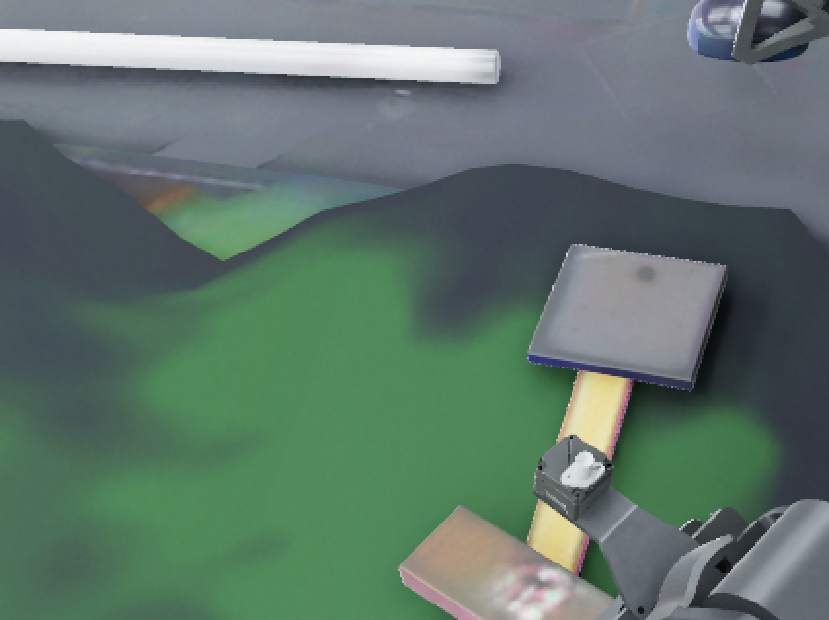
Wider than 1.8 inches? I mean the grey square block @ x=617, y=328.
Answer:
Yep
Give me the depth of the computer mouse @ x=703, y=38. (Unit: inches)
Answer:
41.9 inches
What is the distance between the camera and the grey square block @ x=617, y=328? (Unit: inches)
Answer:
38.9 inches
